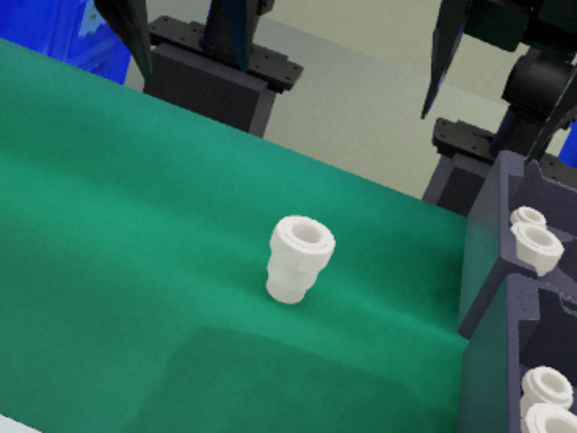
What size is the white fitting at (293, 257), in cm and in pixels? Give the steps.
Physical size ≈ 6.5 cm
Opposite edges: (274, 297), (313, 219)
Size in the image = sqrt((313 - 274)^2 + (297 - 219)^2) = 87 px
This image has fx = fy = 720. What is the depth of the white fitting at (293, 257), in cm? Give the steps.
Depth = focal length * physical size / size in the image = 720 * 6.5 / 87 = 53.8 cm
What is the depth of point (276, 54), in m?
0.956
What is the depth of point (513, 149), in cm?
83.8
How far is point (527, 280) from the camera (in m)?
0.503
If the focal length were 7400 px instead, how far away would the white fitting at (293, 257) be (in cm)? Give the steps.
Depth = focal length * physical size / size in the image = 7400 * 6.5 / 87 = 552.9 cm
